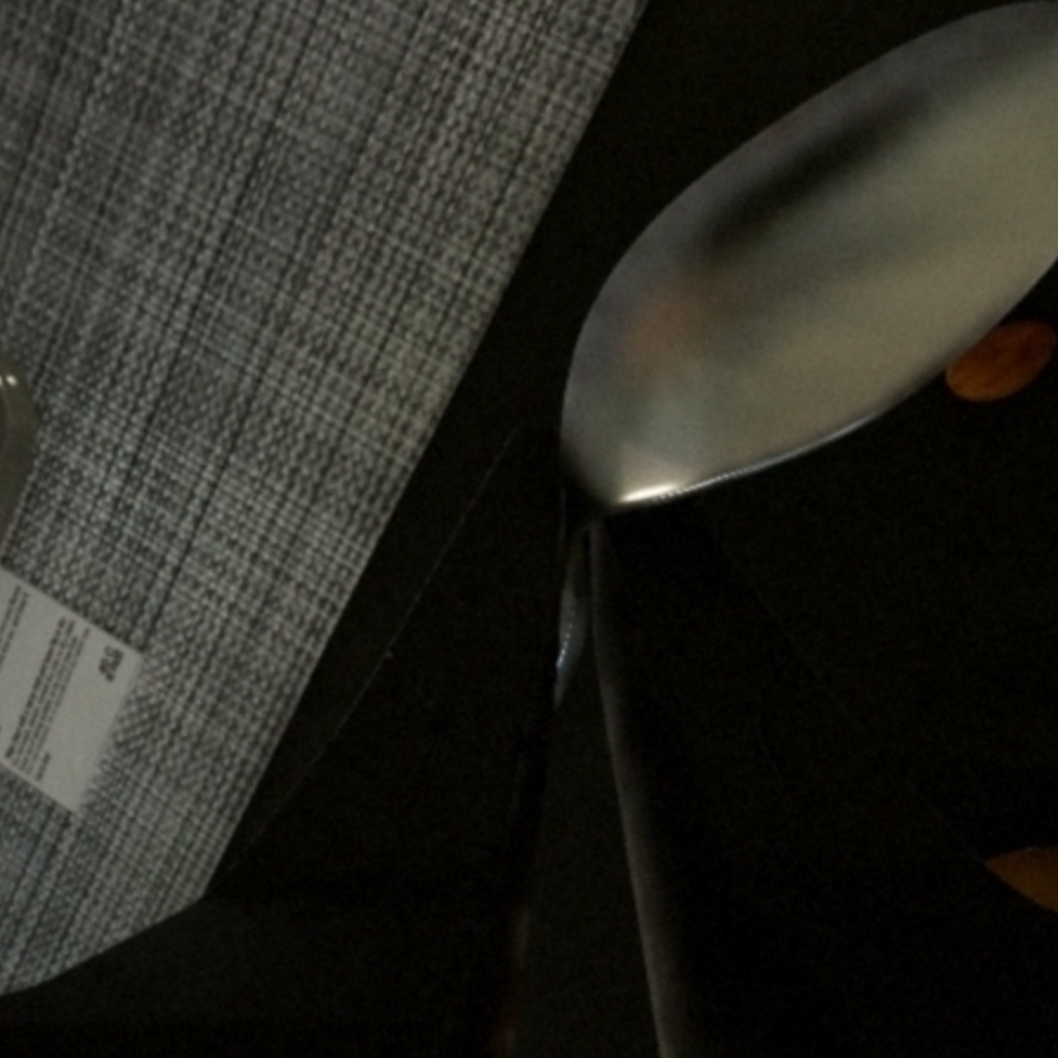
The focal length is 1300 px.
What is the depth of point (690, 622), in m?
0.10
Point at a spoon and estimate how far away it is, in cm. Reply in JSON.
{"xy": [853, 244], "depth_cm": 8.7}
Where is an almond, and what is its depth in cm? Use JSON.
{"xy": [1026, 353], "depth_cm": 21.9}
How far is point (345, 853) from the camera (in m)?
0.08
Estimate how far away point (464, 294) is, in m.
0.25
